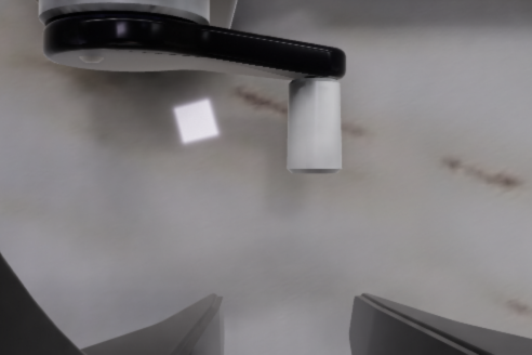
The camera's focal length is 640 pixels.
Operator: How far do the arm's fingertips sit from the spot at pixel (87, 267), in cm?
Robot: The spot at pixel (87, 267) is 6.8cm away.
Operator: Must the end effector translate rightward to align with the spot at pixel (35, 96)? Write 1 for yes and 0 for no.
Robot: 0
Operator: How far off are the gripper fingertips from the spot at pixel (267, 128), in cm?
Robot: The spot at pixel (267, 128) is 6.5cm away.
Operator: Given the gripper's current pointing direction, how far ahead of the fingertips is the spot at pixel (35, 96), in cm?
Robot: About 6.7cm, forward only.
